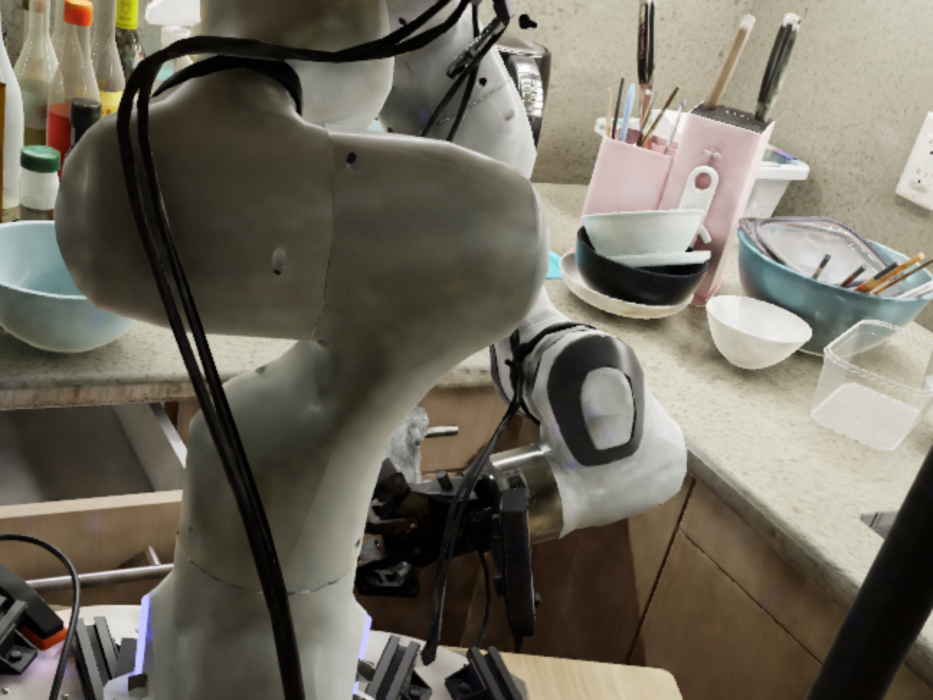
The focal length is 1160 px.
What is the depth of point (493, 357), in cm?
110.9
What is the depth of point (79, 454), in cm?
121.5
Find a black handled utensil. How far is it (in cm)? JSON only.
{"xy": [648, 59], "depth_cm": 156.6}
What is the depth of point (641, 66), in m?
1.568
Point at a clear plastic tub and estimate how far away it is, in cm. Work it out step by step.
Position in the image: (881, 404)
Opposite edges: (823, 359), (931, 407)
Size in pixels = sqrt((931 - 823)^2 + (407 - 359)^2) = 118 px
Actual size: about 13.7 cm
Depth = focal length * actual size / size in pixels = 1160 * 13.7 / 118 = 134.7 cm
